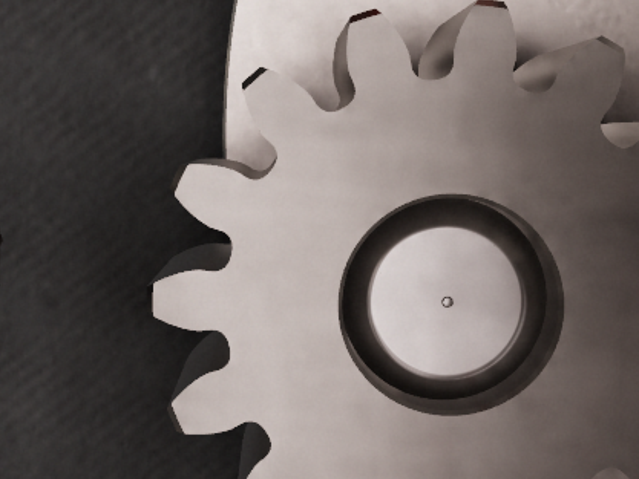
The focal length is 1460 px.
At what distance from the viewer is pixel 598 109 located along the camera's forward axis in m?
0.102

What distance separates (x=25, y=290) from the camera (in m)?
0.135

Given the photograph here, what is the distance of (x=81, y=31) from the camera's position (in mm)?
134

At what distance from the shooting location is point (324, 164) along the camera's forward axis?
101 mm

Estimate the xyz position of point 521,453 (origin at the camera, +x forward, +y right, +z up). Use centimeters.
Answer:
(10.3, 1.4, -1.5)

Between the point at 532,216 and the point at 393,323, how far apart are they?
0.012 meters

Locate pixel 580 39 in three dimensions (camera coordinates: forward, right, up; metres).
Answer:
(0.127, 0.022, 0.017)

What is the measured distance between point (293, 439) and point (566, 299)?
0.021 meters

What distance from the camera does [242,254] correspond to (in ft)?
0.333

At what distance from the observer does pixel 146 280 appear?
13.5cm

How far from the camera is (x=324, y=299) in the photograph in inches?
4.02

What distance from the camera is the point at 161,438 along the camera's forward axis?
0.137 m
